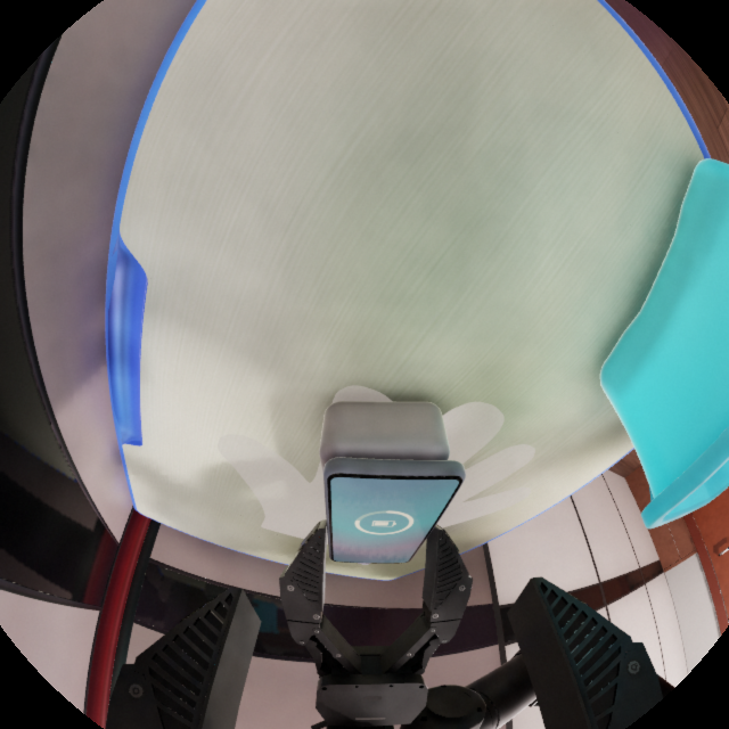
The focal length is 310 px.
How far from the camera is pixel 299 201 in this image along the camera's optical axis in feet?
0.364

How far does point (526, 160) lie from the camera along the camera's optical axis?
0.313 feet

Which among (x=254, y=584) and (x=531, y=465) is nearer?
(x=531, y=465)

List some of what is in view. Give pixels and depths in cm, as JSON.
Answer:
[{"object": "phone", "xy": [381, 514], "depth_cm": 16.6}, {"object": "grey power bank", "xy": [385, 427], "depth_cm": 15.6}]

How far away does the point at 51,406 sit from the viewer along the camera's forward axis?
10.9cm

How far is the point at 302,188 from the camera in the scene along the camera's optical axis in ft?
0.353

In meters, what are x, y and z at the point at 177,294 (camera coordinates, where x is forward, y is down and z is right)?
(0.136, -0.036, -0.096)

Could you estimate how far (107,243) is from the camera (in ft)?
0.382

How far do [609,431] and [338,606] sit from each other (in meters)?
0.486

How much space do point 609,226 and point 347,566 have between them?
1.669ft

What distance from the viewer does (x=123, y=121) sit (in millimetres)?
73

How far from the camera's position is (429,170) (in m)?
0.102

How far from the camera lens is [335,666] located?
15.2cm

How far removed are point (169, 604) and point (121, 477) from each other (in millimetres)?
210

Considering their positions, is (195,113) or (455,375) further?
(455,375)

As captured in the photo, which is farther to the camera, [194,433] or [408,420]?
[194,433]

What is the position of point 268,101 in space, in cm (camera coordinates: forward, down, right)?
(8.4, -10.0, -3.7)

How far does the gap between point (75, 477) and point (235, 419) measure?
15.0 cm
